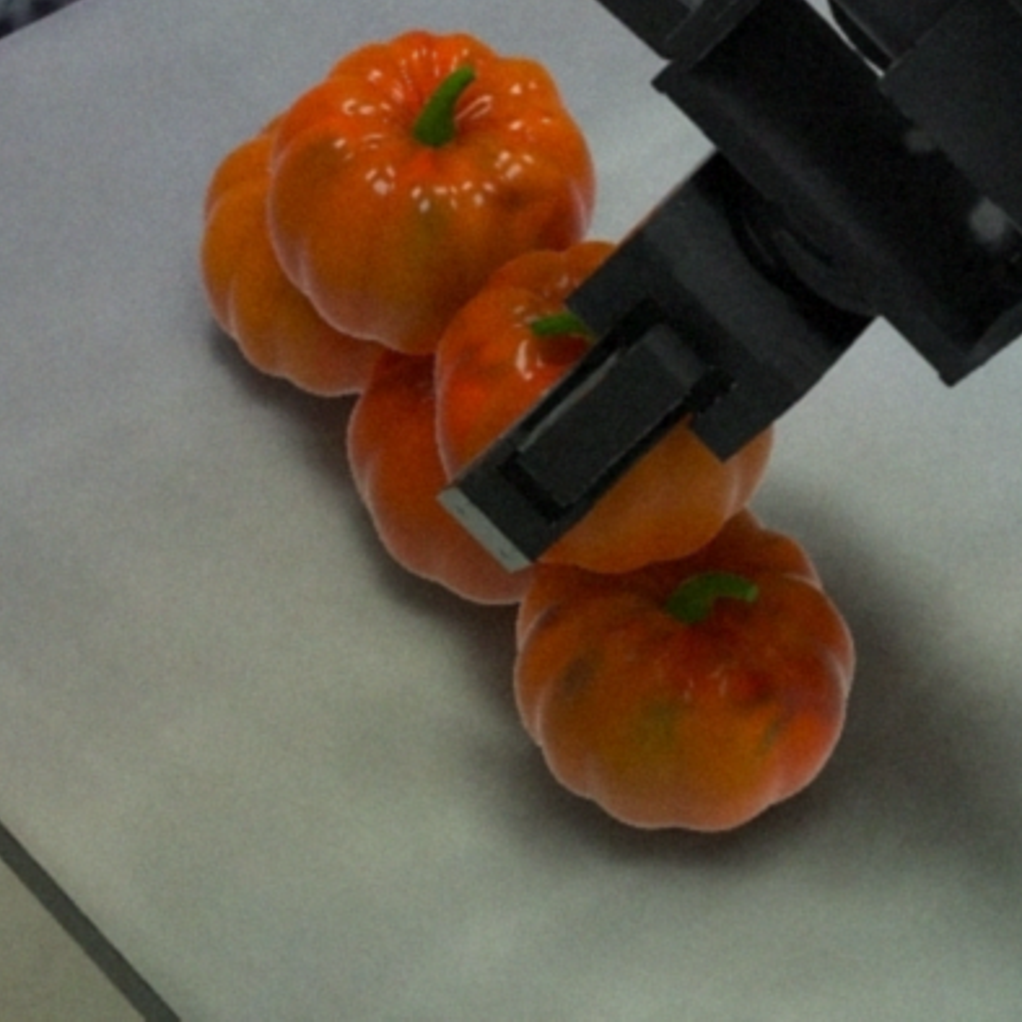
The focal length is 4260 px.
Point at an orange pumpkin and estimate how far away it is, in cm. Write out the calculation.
Position in the image: (693, 660)
Edges: (526, 730), (850, 634)
Apparent size = √((850 − 526)² + (730 − 634)²) = 338 px
Physical size ≈ 8.6 cm
Depth = focal length × physical size / apparent size = 4260 × 8.6 / 338 = 108.4 cm
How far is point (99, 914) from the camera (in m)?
1.08
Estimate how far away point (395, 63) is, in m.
1.12
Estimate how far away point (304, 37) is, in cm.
130.4
